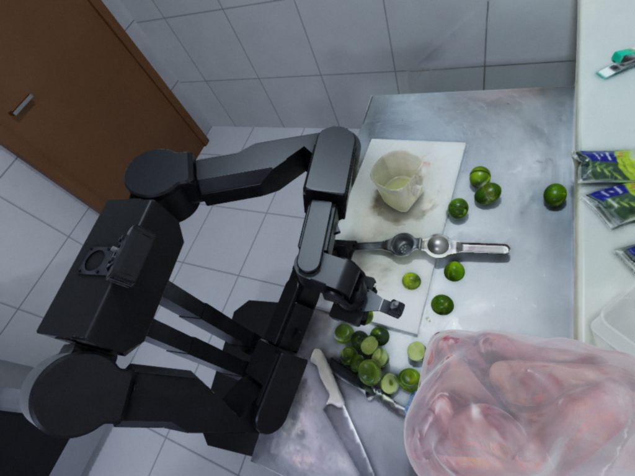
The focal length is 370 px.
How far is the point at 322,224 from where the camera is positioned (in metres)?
0.69

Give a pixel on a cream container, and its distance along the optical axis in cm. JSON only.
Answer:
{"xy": [403, 191], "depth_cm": 93.2}

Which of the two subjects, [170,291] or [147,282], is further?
[170,291]

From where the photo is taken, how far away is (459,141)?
1.10m

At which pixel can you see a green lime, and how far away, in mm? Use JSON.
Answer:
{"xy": [406, 379], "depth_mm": 801}

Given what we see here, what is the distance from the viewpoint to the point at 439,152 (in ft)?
3.56

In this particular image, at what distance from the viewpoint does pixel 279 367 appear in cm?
76.5

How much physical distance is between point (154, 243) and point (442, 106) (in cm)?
96.7

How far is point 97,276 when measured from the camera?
61.5cm

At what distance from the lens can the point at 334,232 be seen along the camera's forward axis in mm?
715

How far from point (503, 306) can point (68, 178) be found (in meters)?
2.16

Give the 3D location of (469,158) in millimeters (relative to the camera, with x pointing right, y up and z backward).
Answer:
(431, 225, -1055)

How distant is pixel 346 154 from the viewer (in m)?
0.73

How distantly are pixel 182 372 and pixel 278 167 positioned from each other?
0.44 meters

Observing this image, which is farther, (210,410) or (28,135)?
(28,135)

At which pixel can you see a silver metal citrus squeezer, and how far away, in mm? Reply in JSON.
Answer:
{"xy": [440, 246], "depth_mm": 888}

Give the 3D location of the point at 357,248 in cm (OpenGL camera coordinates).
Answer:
(10.8, -2.8, -100.2)

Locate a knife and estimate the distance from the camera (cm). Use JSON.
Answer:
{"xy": [359, 457], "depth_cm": 76.4}

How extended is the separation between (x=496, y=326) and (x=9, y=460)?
1.82 meters

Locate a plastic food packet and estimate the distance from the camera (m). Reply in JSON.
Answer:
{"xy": [612, 165], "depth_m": 0.783}

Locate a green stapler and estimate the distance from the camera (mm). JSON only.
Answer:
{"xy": [624, 61], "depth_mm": 901}

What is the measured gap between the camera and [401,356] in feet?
2.77

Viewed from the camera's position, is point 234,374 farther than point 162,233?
Yes
